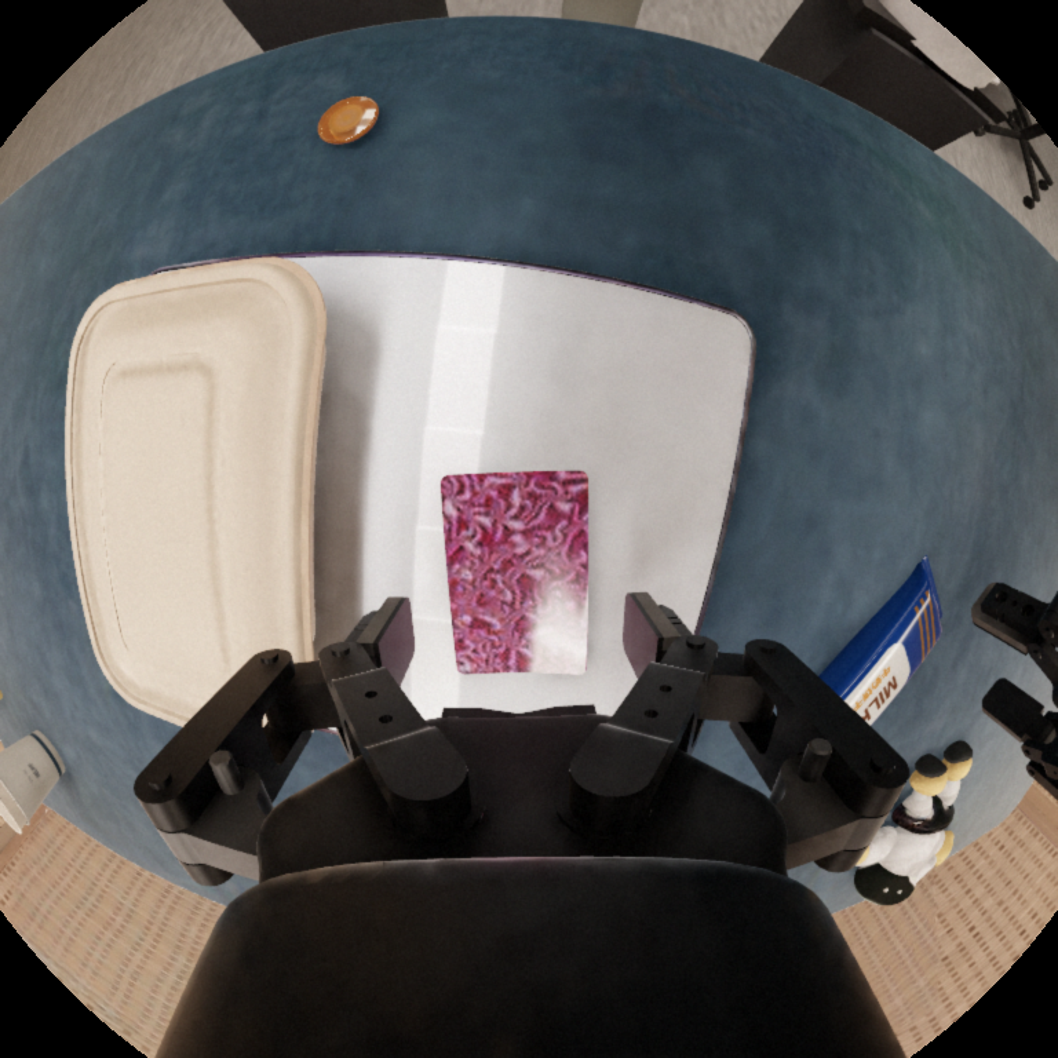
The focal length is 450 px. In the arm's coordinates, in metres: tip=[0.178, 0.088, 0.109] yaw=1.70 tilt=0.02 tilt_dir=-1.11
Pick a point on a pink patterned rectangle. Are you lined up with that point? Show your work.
Pink patterned rectangle: at (540, 544)
Where the gripper would land: (519, 588)
Offset right in the image ≈ 0.009 m
Offset up in the image ≈ 0.018 m
Image right, in the arm's axes = (cos(yaw), sin(yaw)) = (cos(1.70), sin(1.70)) = (-0.129, 0.992)
Image up, in the arm's axes = (-sin(yaw), cos(yaw)) = (-0.992, -0.129)
Move = offset right × image right + offset up × image up = 0.009 × (-0.129, 0.992) + 0.018 × (-0.992, -0.129) = (-0.019, 0.007) m
New position = tip + move = (0.178, 0.088) + (-0.019, 0.007) = (0.159, 0.095) m
Length of the move = √((-0.019)² + 0.007²) = 0.02025 m
Lined up (within 0.02 m)? 0.02025 ≥ 0.02, so no
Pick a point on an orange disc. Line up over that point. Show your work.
Orange disc: at (357, 112)
Where the gripper would land: (519, 588)
Offset right in the image ≈ -0.069 m
Offset up in the image ≈ 0.217 m
Image right, in the arm's axes = (cos(yaw), sin(yaw)) = (cos(1.70), sin(1.70)) = (-0.129, 0.992)
Image up, in the arm's axes = (-sin(yaw), cos(yaw)) = (-0.992, -0.129)
Move = offset right × image right + offset up × image up = -0.069 × (-0.129, 0.992) + 0.217 × (-0.992, -0.129) = (-0.206, -0.096) m
New position = tip + move = (0.178, 0.088) + (-0.206, -0.096) = (-0.028, -0.008) m
Length of the move = √((-0.206)² + (-0.096)²) = 0.227 m
Lined up before moving (within 0.02 m)? 0.227 ≥ 0.02, so no
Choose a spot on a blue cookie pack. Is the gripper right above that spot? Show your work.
Blue cookie pack: at (911, 634)
Where the gripper would land: (519, 588)
Offset right in the image ≈ 0.211 m
Offset up in the image ≈ -0.035 m
Image right, in the arm's axes = (cos(yaw), sin(yaw)) = (cos(1.70), sin(1.70)) = (-0.129, 0.992)
Image up, in the arm's axes = (-sin(yaw), cos(yaw)) = (-0.992, -0.129)
Move = offset right × image right + offset up × image up = 0.211 × (-0.129, 0.992) + (-0.035) × (-0.992, -0.129) = (0.008, 0.214) m
New position = tip + move = (0.178, 0.088) + (0.008, 0.214) = (0.186, 0.302) m
Length of the move = √(0.008² + 0.214²) = 0.214 m
Lined up (within 0.02 m)? 0.214 ≥ 0.02, so no
